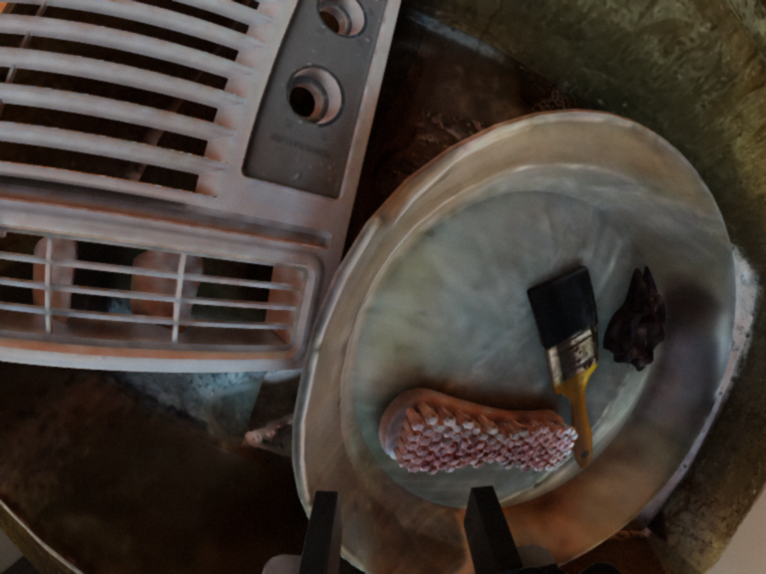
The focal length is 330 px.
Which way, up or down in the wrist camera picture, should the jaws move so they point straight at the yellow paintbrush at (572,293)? Up
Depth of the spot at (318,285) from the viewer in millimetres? Approx. 176 mm
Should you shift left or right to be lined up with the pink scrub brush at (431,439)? Right
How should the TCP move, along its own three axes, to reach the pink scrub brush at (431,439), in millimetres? Right 24 mm, down 39 mm, forward 95 mm
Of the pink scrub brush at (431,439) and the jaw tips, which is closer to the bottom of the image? The jaw tips
